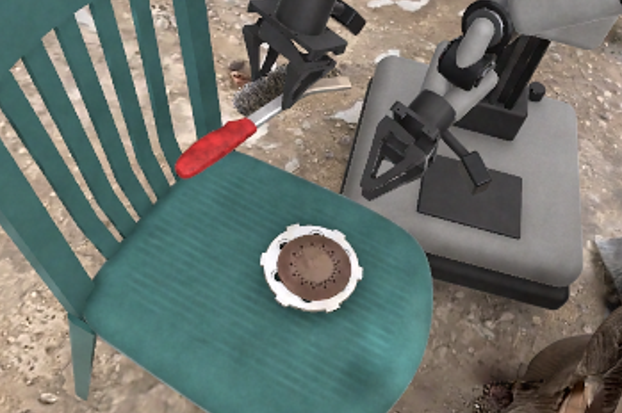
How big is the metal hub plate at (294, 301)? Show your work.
True size ≈ 12.7 cm
Endpoints: (260, 264), (361, 272)
Size in pixels = √((361 − 260)² + (272 − 264)²) = 101 px
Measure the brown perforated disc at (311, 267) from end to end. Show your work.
True size ≈ 9.4 cm
Endpoints: (276, 267), (350, 267)
Size in pixels = 350 − 276 = 74 px
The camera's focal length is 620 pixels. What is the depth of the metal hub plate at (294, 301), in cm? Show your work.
Depth = focal length × true size / size in pixels = 620 × 12.7 / 101 = 78.0 cm
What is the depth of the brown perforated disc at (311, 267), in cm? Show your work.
Depth = focal length × true size / size in pixels = 620 × 9.4 / 74 = 78.8 cm
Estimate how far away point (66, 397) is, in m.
1.032
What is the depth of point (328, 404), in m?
0.707
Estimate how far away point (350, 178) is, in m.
1.181
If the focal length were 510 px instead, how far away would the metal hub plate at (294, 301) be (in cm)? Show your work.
Depth = focal length × true size / size in pixels = 510 × 12.7 / 101 = 64.1 cm
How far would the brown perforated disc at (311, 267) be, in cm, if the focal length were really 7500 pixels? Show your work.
Depth = focal length × true size / size in pixels = 7500 × 9.4 / 74 = 952.7 cm
